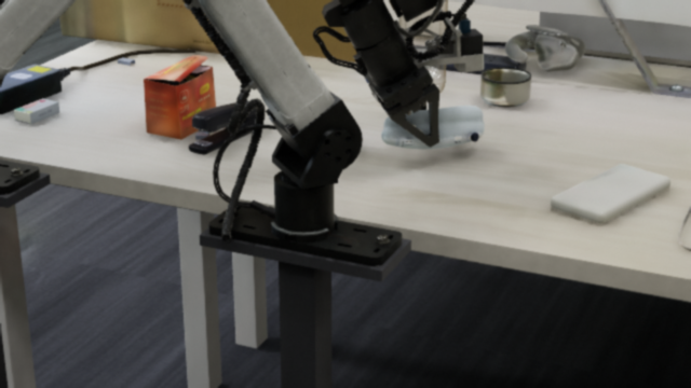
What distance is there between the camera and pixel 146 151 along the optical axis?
1.620 meters

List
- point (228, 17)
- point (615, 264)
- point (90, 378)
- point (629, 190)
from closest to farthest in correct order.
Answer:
point (228, 17) → point (615, 264) → point (629, 190) → point (90, 378)

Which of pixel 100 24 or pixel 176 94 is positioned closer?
pixel 176 94

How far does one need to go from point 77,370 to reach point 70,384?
5.3 centimetres

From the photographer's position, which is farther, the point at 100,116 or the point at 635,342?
the point at 635,342

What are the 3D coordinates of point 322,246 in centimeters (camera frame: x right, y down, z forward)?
(-2.4, 5.3, 129.4)

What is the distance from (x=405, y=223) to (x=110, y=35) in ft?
2.815

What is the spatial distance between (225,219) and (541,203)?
375 millimetres

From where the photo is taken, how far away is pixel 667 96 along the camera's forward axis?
1818mm

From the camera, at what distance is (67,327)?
2.692 meters

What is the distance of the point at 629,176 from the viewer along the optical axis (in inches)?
58.98

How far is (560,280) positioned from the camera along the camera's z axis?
9.470 ft

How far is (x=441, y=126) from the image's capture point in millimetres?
1569

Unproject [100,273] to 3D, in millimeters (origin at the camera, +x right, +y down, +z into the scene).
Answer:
(-565, 183, 2928)

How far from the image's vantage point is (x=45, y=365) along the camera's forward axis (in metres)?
2.544

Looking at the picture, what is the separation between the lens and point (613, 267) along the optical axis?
131.2cm

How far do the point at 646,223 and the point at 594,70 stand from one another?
1.870 ft
